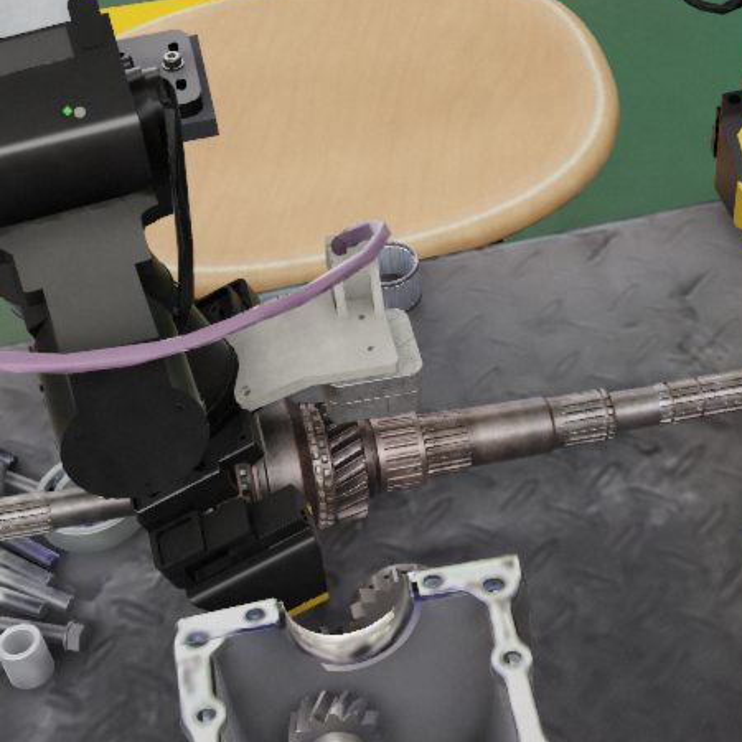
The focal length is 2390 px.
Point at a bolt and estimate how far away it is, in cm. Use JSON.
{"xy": [14, 597], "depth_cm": 105.9}
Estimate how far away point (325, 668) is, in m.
0.930
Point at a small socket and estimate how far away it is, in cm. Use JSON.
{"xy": [37, 660], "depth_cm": 102.1}
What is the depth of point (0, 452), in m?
1.127
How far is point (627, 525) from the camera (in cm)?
106.8
